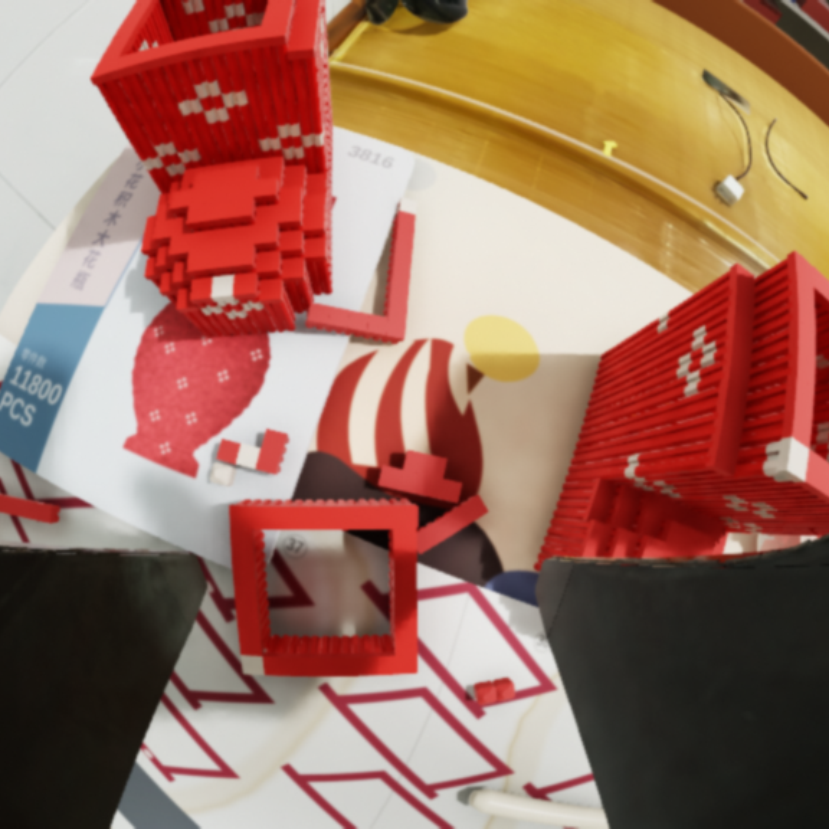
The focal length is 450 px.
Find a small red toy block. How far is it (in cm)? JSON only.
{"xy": [412, 479], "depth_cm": 15.0}
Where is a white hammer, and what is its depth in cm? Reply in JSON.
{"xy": [557, 813], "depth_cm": 12.4}
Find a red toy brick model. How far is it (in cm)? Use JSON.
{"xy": [262, 222], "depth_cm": 12.2}
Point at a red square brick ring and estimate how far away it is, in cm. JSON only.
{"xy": [315, 655], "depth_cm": 12.5}
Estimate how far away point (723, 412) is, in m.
0.083
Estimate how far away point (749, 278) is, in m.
0.090
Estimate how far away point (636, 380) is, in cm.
13.2
